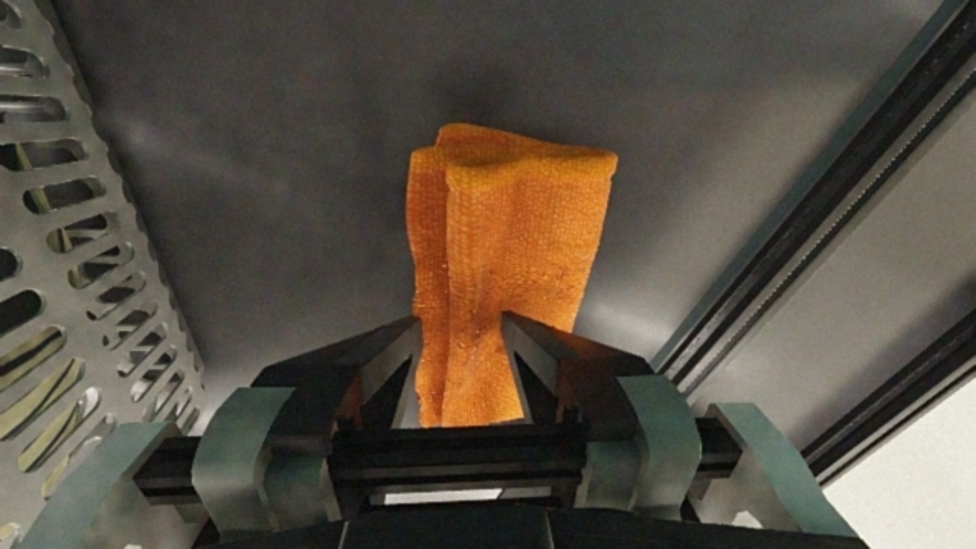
the grey shopping basket located at (46, 32) z-depth: 13.1 cm.
the grey shopping basket located at (46, 32) vertical alignment error from the gripper's centerline, hand camera: Up by 11.0 cm.
the grey shopping basket located at (46, 32) left/right from fingers: Left by 14.9 cm.
